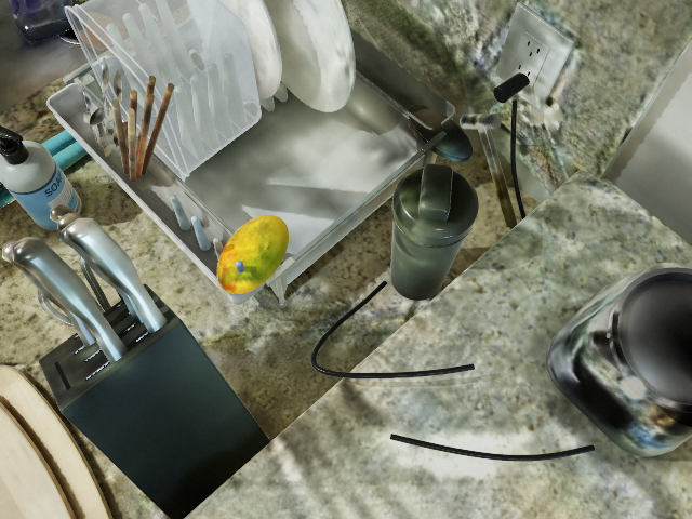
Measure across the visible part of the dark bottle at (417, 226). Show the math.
True size ≈ 8.7 cm
Opposite edges: (391, 213), (459, 248)
Apparent size = √((459 − 391)² + (248 − 213)²) = 76 px
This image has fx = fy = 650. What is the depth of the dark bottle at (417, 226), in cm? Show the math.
Depth = focal length × true size ÷ apparent size = 650 × 8.7 ÷ 76 = 74.4 cm
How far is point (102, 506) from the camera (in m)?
0.711
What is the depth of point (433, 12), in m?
0.829
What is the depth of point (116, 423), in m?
0.587
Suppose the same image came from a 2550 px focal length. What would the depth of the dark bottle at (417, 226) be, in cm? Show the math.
Depth = focal length × true size ÷ apparent size = 2550 × 8.7 ÷ 76 = 291.9 cm
